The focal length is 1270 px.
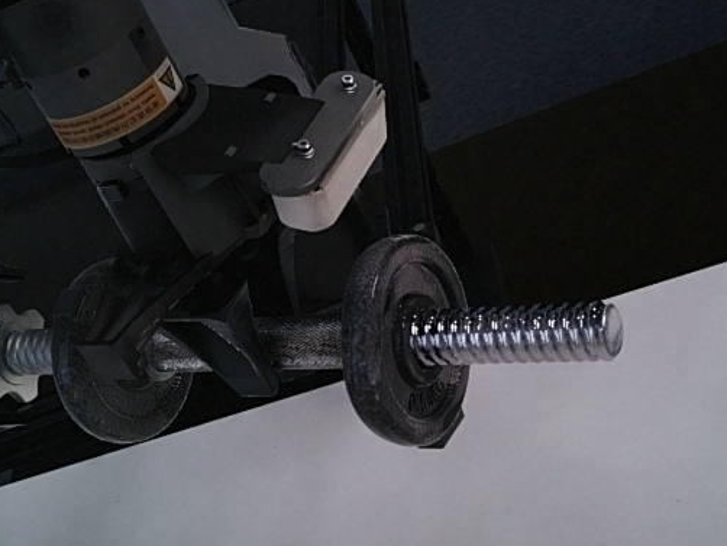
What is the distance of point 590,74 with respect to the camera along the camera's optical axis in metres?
2.520

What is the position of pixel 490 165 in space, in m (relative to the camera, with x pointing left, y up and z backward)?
(-0.240, 0.203, -2.404)

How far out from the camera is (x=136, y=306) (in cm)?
52.7

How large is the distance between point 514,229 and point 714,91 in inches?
17.82

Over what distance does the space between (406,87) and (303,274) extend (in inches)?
13.86

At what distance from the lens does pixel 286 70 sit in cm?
77.9

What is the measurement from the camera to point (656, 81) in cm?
238.9

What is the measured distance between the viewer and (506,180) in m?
2.343

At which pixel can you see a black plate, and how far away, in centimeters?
(436, 397), 57.0 centimeters

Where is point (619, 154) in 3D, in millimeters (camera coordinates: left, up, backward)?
(-455, 211, -2256)

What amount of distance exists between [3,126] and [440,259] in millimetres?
205

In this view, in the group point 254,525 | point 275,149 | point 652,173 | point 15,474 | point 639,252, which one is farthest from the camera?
point 652,173

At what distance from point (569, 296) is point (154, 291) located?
153.8 cm

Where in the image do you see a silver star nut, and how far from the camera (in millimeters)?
[28, 390], 697 millimeters

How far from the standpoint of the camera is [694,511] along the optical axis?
2.149 ft

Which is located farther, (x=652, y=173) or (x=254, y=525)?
(x=652, y=173)

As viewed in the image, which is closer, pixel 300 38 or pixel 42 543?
pixel 42 543

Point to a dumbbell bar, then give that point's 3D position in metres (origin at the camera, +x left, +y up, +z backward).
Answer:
(598, 335), at (-0.093, -0.025, -0.502)

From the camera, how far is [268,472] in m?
0.819

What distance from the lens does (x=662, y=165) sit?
7.135 feet
